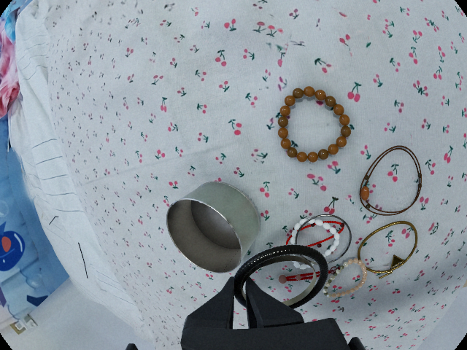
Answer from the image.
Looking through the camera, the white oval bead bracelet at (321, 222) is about nineteen centimetres away.
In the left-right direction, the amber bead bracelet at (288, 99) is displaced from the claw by four centimetres right.
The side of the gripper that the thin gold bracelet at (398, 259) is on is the right.
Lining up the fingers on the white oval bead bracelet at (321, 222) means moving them nine centimetres right and three centimetres up.
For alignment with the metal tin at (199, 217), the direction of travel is left.
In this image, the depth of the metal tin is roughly twenty-six centimetres.
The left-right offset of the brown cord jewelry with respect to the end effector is thirteen centimetres right.
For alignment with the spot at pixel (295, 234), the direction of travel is right.
